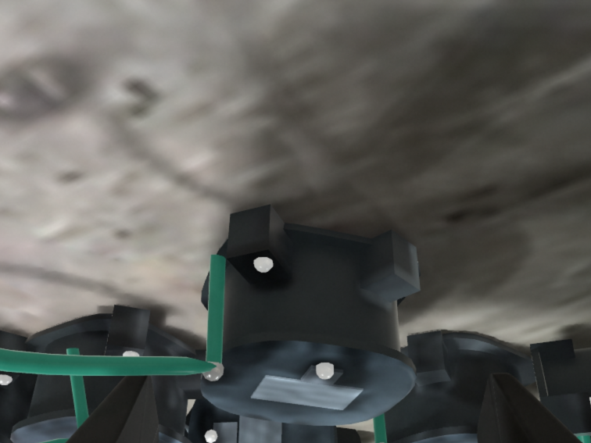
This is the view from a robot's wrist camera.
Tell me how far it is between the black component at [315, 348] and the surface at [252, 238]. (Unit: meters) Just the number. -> 0.019
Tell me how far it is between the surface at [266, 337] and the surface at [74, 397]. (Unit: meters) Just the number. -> 0.043
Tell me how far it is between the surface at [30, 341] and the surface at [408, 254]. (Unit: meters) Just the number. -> 0.083
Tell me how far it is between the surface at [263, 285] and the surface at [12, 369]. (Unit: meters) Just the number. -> 0.042
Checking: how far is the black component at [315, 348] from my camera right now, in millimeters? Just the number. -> 104
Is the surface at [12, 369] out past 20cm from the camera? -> no
